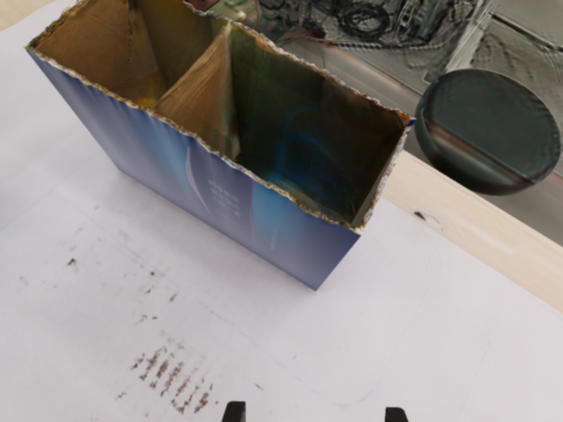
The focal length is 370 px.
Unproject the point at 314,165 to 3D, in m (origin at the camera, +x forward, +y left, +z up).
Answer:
(0.353, -0.032, 0.043)

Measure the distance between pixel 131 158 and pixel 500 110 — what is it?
0.757m

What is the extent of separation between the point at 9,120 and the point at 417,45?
1448 millimetres

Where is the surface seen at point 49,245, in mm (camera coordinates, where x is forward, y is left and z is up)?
(369, 221, -33)

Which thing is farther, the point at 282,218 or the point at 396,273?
the point at 396,273

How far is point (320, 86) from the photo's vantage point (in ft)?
0.871

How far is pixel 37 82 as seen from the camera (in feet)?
1.477

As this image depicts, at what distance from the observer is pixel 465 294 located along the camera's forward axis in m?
0.361

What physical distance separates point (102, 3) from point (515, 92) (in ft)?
2.741

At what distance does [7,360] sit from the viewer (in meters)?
0.326

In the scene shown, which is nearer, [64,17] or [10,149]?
[64,17]

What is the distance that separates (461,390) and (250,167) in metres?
0.302

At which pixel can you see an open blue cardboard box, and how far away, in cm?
(267,149), 37.8 cm

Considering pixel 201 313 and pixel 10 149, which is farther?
pixel 10 149

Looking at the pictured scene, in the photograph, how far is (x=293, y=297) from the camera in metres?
0.355

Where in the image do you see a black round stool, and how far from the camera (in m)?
(499, 152), 0.715 m

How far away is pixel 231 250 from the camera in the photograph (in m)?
0.372

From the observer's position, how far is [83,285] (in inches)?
13.93

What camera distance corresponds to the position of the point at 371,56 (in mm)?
1414
